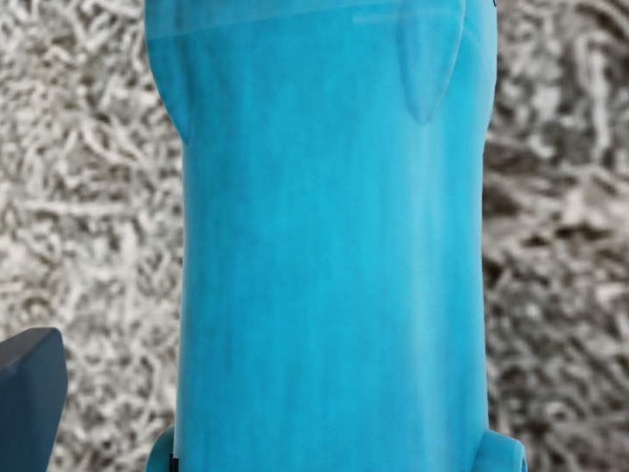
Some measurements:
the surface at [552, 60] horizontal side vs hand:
Right.
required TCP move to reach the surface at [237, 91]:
Left: 2 cm, then up: 3 cm, then forward: 3 cm.
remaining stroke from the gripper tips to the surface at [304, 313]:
1 cm.
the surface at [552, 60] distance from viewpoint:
18 cm.
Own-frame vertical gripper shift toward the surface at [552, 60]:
Up.
